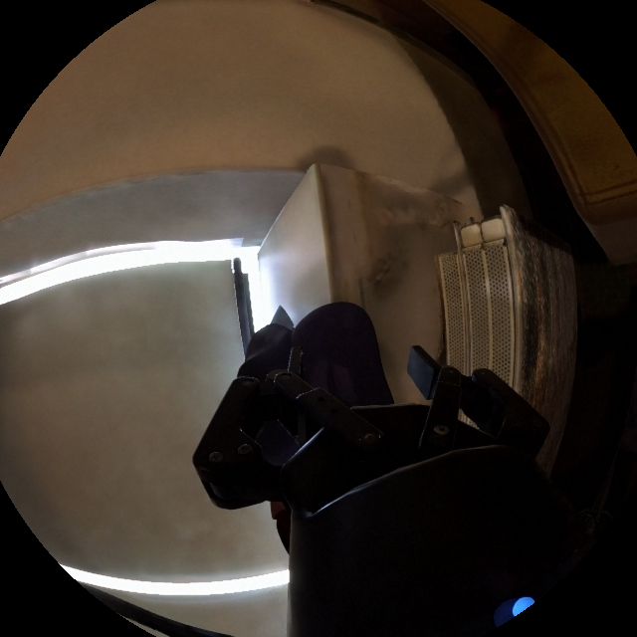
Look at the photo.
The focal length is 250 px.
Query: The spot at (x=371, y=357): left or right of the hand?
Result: right
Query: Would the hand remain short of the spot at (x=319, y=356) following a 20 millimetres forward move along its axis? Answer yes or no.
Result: yes
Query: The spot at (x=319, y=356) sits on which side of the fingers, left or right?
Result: left
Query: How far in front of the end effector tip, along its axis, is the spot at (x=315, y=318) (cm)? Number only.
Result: 6.8
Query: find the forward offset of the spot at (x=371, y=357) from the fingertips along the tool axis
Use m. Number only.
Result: 0.010
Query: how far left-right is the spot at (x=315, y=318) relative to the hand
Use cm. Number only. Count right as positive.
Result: -2.9
